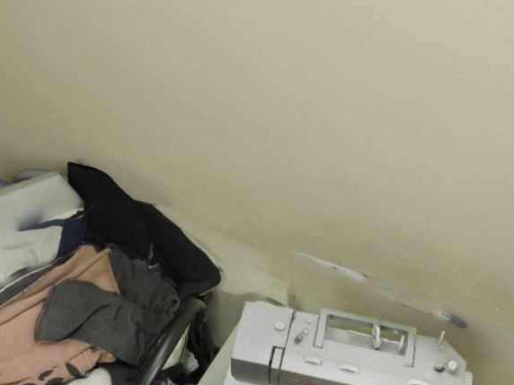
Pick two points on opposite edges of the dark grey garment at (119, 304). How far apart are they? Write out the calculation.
True span ~ 23.4 cm
Endpoints: (52, 287), (173, 319)
Apparent span = sqrt((173 - 52)**2 + (319 - 287)**2) = 125 px
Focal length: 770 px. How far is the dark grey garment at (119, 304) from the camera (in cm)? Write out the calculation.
Depth = focal length * true span / apparent span = 770 * 23.4 / 125 = 144.1 cm
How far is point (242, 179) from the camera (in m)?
1.306
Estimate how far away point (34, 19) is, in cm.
122.4
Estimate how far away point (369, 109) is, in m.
1.027
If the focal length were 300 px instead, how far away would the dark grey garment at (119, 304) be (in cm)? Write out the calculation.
Depth = focal length * true span / apparent span = 300 * 23.4 / 125 = 56.2 cm
